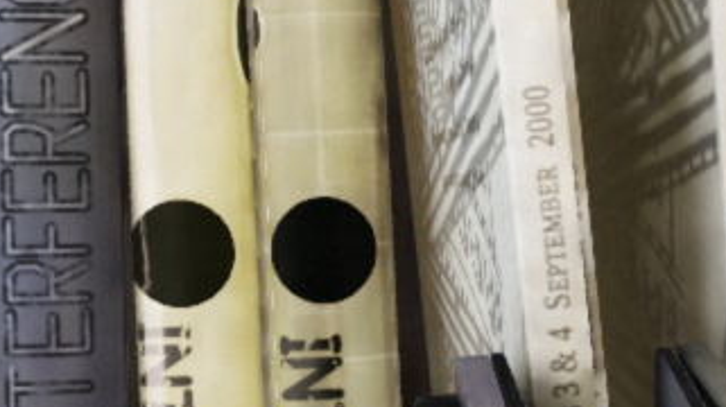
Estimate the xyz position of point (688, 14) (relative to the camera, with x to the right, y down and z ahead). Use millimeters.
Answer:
(48, -28, 174)

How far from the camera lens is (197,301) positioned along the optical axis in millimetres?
260

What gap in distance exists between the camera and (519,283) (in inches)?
6.21

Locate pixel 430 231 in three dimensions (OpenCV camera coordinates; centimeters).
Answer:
(1.6, 0.7, 27.8)

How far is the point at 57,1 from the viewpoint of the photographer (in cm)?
25.8

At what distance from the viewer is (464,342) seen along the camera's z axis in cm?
23.1

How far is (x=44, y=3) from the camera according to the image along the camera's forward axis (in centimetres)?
25.8

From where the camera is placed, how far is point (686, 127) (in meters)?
0.18

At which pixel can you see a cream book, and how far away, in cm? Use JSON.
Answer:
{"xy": [331, 263], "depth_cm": 26.1}

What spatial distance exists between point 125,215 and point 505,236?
0.13m

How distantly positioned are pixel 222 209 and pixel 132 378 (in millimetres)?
46

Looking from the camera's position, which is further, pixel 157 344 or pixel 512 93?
pixel 157 344

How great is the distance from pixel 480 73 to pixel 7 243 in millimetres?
130

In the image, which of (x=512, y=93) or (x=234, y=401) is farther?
(x=234, y=401)

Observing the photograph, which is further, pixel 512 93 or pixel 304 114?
pixel 304 114

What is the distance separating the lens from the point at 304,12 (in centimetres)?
26.0

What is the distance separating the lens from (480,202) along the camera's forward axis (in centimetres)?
18.7
